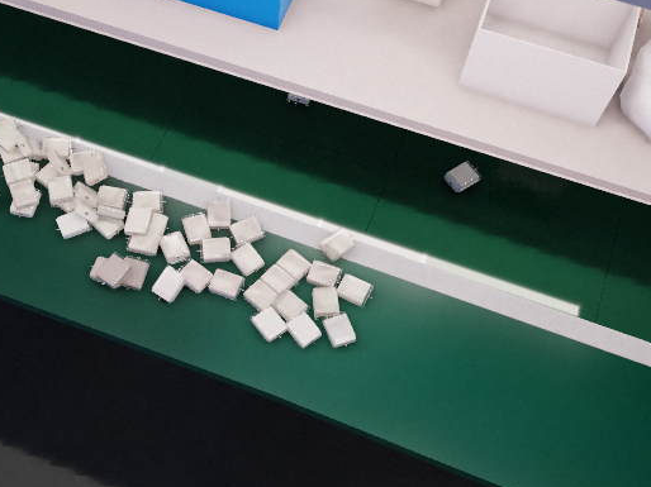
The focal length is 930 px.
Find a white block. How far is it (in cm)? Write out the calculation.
Location: (336, 239)
Endpoints: (323, 254), (351, 235)
Size in pixels = √((351 - 323)² + (254 - 235)²) = 34 px
Real size ≈ 5.9 cm
Distance from the camera = focal length × real size / size in pixels = 930 × 5.9 / 34 = 161.4 cm
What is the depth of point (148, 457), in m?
2.162
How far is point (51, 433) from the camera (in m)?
2.183
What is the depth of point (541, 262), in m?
1.603
